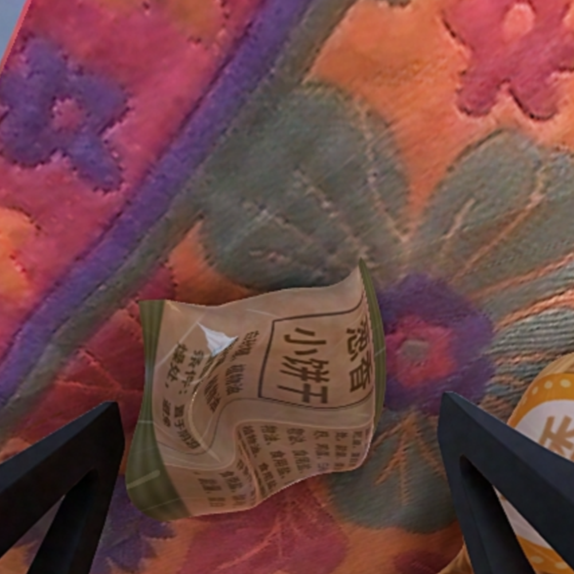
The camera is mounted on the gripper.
- Which of the spot at pixel 569,355 or the small biscuit pack at 277,367 is the shorter distance from the camera?
- the small biscuit pack at 277,367
- Let me know the depth of the spot at pixel 171,182.
- 0.103 metres
- What is the distance between the camera and the spot at pixel 539,438?
- 0.112 metres
- does the spot at pixel 282,555 sit closer to the lens than the spot at pixel 106,23 does
- no
- the depth at the spot at pixel 41,563?
- 0.094 metres
- What's the length of the vector from the spot at pixel 106,23 to the small biscuit pack at 277,367?
- 0.078 metres
- how far between the spot at pixel 569,355 and the spot at pixel 539,438
- 0.025 metres
- For the log: distance between the spot at pixel 41,563 and the spot at pixel 319,328?
- 0.069 metres
